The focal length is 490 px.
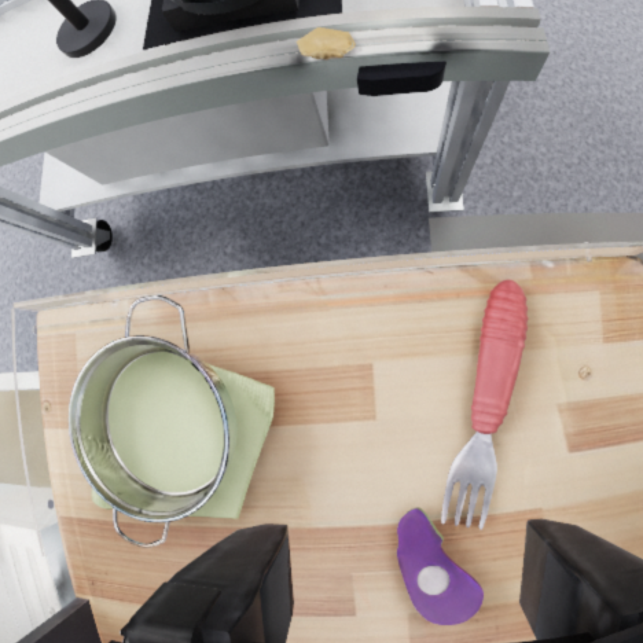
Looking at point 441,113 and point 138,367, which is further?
point 441,113

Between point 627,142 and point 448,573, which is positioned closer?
point 448,573

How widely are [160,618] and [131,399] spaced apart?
0.715 ft

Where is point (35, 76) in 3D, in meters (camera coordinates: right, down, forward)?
(-0.264, -0.218, 0.349)

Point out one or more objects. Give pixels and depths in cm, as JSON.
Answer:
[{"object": "fork", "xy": [495, 353], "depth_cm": 22.7}, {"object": "silver metal container", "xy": [98, 451], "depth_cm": 24.7}, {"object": "purple toy eggplant", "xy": [438, 598], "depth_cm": 22.1}]

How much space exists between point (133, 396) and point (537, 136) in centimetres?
76.4

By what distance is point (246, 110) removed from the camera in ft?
1.589

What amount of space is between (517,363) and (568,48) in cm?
82.7

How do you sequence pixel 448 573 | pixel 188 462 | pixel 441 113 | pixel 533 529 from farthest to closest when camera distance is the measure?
pixel 441 113 > pixel 188 462 > pixel 448 573 > pixel 533 529

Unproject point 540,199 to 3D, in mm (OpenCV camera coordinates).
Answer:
(360, -205, 730)

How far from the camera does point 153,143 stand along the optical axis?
536mm

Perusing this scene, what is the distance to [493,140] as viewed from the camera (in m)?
0.748

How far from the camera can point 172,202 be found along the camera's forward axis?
82.5 centimetres

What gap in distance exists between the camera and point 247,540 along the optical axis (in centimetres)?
9.2

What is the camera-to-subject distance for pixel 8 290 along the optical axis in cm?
87.5

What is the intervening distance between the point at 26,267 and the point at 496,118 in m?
0.941

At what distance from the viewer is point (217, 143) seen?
0.560 meters

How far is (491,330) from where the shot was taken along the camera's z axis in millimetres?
229
